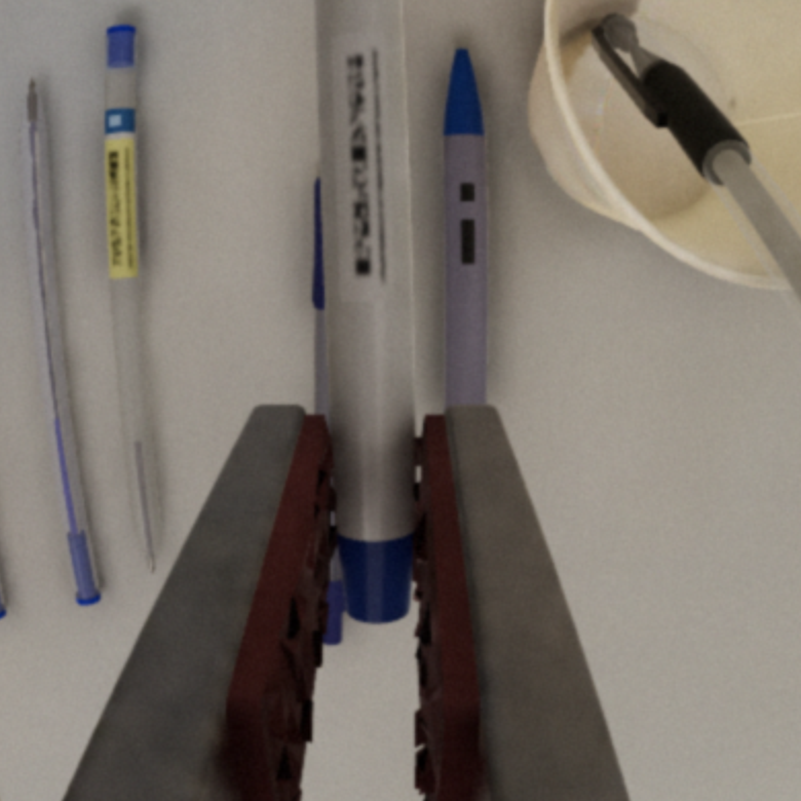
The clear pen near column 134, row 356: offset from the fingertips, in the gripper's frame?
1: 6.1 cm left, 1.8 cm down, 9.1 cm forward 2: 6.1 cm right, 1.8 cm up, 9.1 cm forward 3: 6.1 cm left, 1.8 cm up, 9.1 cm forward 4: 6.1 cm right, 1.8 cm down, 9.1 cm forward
1
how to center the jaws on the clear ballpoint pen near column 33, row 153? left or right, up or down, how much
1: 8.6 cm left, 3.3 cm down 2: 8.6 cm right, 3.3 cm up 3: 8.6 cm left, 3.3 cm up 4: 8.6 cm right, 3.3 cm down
3
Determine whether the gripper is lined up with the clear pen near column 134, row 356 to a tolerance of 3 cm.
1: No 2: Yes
1
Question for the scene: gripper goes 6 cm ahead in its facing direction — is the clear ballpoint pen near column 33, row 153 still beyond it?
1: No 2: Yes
2
